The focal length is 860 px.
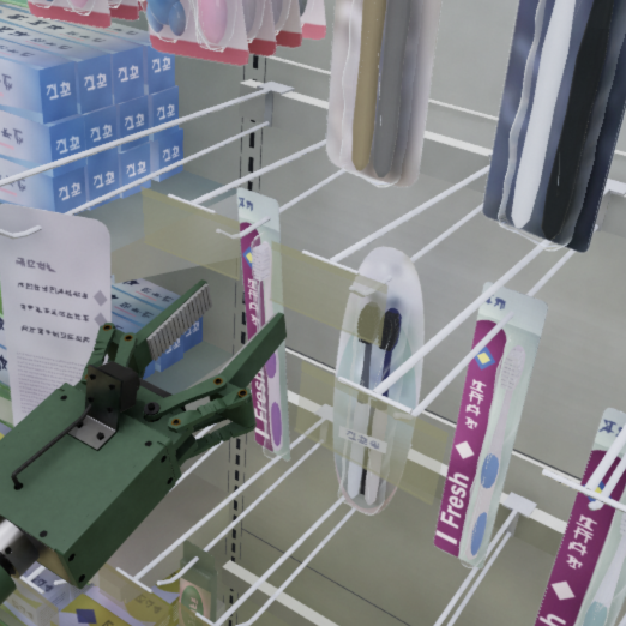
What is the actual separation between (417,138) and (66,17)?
239 millimetres

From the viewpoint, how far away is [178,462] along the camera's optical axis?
0.54m

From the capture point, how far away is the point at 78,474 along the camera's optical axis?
504 mm

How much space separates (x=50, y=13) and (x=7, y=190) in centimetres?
27.9

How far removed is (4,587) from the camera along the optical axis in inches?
18.58

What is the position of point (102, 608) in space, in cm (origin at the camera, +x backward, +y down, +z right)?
(-109.7, 38.1, -27.1)

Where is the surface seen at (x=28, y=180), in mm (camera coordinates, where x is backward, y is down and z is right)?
(-764, -117, -252)

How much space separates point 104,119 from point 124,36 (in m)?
0.09

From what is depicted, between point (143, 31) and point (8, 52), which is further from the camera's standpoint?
point (143, 31)

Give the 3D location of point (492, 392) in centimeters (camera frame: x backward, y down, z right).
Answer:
(-56.7, 5.3, 11.9)

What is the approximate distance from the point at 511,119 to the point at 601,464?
0.563 feet

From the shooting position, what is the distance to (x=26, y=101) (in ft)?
2.37

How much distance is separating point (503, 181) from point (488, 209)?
1.8cm

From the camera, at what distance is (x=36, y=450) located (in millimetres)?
519

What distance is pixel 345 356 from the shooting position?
2.021 feet

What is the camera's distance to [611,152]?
1.288ft

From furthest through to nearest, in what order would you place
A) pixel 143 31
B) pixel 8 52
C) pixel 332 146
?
pixel 143 31 > pixel 8 52 > pixel 332 146

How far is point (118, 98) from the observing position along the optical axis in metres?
0.78

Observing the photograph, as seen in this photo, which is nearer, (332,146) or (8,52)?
(332,146)

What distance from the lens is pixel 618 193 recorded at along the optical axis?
2.025 ft

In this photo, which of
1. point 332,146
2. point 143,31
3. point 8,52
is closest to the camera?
point 332,146

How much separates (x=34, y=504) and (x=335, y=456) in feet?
0.83
